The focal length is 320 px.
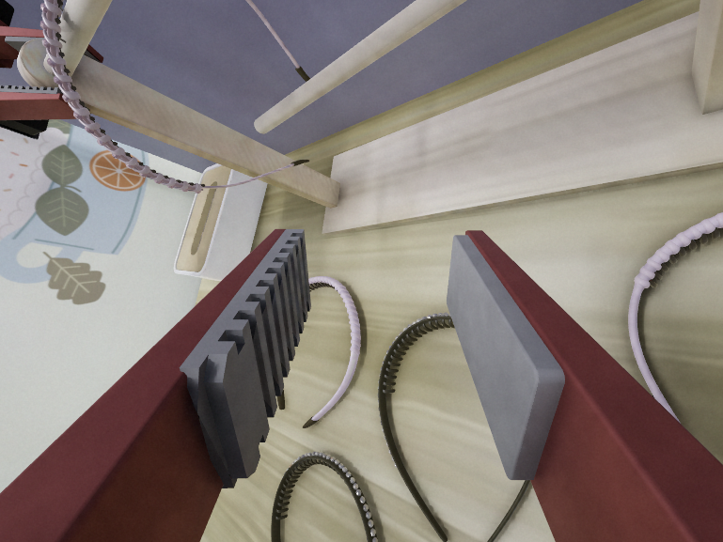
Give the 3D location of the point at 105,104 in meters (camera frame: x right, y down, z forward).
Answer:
(-0.159, -0.106, 0.202)

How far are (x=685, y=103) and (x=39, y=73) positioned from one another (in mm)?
367

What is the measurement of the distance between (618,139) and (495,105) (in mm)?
97

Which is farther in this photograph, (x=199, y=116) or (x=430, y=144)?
(x=430, y=144)

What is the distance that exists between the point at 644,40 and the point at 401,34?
0.558 ft

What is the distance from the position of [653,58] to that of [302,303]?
0.26 metres

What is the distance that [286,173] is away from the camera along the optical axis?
1.005ft

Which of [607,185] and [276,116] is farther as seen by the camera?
[276,116]

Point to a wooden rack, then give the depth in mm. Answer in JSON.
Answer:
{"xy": [633, 108], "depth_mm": 179}

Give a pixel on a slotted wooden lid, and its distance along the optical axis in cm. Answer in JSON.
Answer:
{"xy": [191, 260], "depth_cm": 49.1}

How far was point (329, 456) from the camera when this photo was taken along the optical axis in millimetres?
289

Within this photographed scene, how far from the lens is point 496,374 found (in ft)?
0.14

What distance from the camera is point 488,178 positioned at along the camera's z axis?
9.37 inches

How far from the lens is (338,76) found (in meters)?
0.18

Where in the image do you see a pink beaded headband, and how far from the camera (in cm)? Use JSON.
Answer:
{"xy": [50, 23], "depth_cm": 14.1}

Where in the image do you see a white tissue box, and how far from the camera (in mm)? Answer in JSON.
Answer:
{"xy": [243, 209], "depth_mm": 478}

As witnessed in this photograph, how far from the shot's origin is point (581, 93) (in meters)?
0.20

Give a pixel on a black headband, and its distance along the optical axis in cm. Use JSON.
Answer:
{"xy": [389, 442], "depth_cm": 25.2}

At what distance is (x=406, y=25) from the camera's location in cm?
14.2

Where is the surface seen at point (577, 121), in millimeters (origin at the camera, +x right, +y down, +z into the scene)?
(151, -104, 200)

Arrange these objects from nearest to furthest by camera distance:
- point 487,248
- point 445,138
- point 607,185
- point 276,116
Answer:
point 487,248
point 607,185
point 276,116
point 445,138

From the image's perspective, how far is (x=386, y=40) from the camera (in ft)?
0.50
